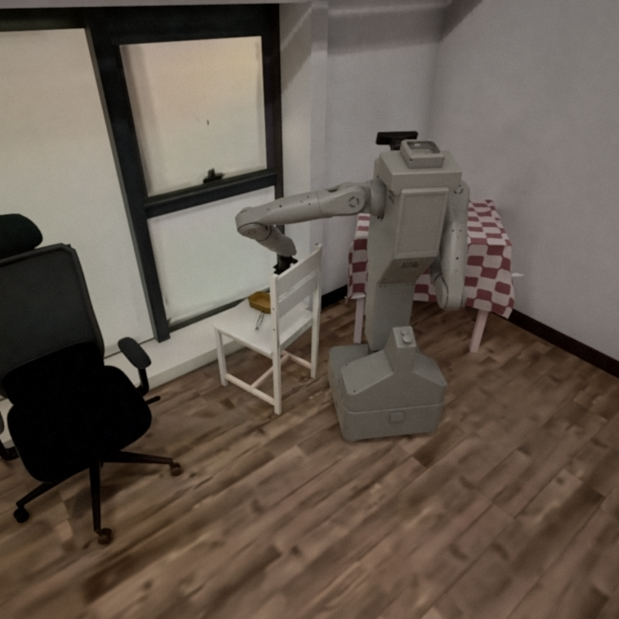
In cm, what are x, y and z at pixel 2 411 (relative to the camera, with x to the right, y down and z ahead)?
(-156.9, 52.1, 243.4)

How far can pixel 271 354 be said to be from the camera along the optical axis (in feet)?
7.534

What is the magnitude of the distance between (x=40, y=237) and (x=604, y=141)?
2.709 metres

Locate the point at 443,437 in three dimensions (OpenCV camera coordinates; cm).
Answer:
(68.4, 65.3, 241.9)

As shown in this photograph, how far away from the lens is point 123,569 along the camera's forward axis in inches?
73.47

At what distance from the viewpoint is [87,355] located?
2122 mm

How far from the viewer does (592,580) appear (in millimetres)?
1847

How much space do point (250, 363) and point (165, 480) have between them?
879 mm

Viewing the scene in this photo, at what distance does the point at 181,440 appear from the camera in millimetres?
2394

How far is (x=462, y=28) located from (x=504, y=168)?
0.858 metres

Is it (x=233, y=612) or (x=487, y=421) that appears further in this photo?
(x=487, y=421)

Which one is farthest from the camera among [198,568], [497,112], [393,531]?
[497,112]

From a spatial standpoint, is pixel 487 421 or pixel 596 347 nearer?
pixel 487 421

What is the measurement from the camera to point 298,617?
1.730 metres

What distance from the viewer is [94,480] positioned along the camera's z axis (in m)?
2.025

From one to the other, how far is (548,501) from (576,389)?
2.772 feet

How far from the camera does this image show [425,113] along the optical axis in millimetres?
3161
